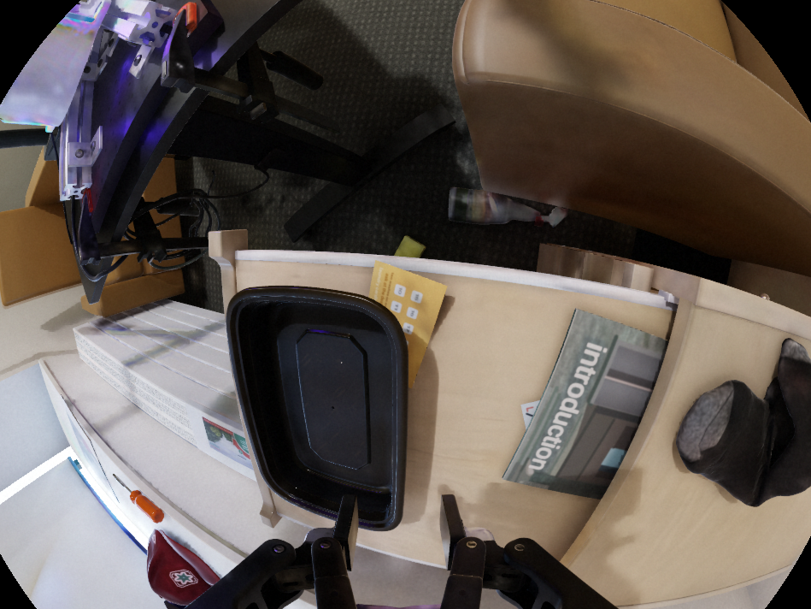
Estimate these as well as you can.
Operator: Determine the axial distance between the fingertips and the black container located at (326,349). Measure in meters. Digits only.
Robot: 0.106
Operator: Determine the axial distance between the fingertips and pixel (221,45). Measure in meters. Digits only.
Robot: 0.031
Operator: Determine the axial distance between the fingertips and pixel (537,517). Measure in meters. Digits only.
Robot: 0.094
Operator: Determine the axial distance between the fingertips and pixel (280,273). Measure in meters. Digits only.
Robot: 0.110
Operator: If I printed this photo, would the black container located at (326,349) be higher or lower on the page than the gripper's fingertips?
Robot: higher
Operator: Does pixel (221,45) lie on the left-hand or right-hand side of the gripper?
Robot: left
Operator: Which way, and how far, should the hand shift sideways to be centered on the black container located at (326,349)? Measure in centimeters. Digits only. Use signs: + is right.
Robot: -5.9
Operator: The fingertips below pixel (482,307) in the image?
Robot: yes
